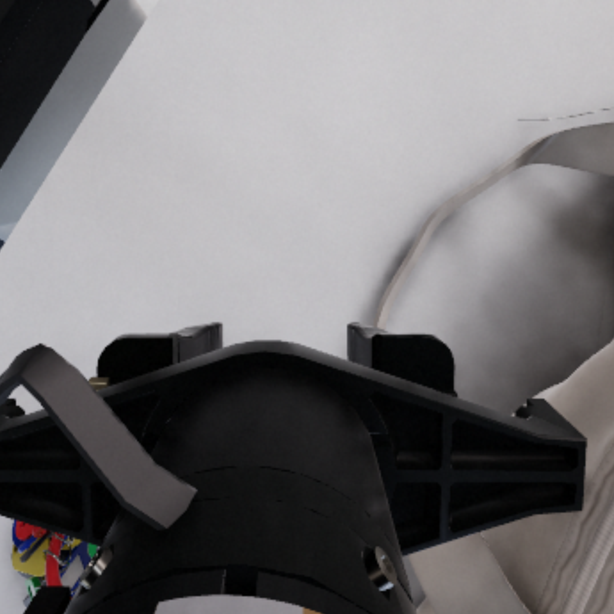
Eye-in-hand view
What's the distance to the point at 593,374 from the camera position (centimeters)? It's about 21.3 centimeters away.
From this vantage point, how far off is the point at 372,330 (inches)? Maybe 6.6 inches.
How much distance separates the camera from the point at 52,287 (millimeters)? The camera is 256 millimeters from the point at 52,287.
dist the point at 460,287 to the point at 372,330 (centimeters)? I'd say 15.3 centimeters.
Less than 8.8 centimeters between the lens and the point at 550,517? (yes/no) No
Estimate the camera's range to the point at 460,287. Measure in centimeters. Looks like 29.4 centimeters.
